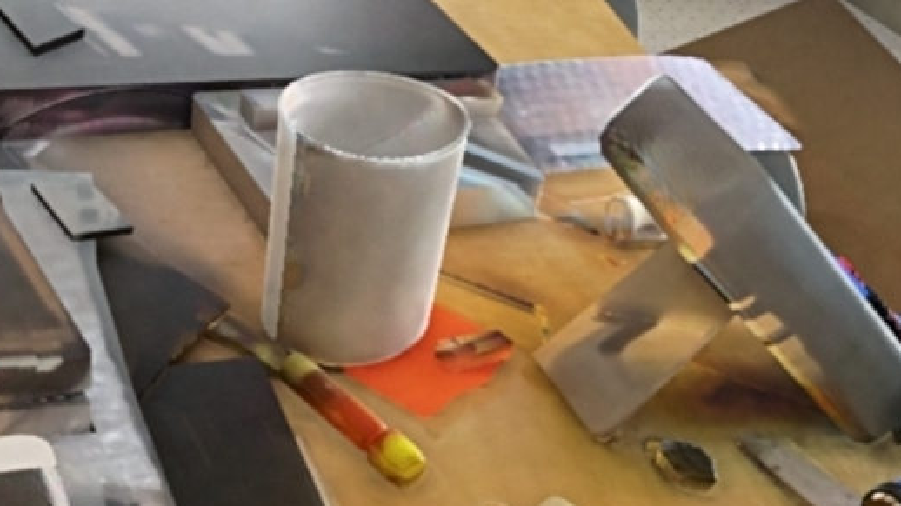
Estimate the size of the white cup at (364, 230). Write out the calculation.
Physical size: about 12.5 cm
Edge pixels: (354, 364), (377, 73)
Size in the image = sqrt((377 - 354)^2 + (364 - 73)^2) = 292 px
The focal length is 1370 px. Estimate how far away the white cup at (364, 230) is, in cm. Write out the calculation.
Distance from the camera = focal length * physical size / size in the image = 1370 * 12.5 / 292 = 58.6 cm
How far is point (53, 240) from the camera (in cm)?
58.7
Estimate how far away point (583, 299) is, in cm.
67.1
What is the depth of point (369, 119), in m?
0.595
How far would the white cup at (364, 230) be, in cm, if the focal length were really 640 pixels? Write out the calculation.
Distance from the camera = focal length * physical size / size in the image = 640 * 12.5 / 292 = 27.4 cm
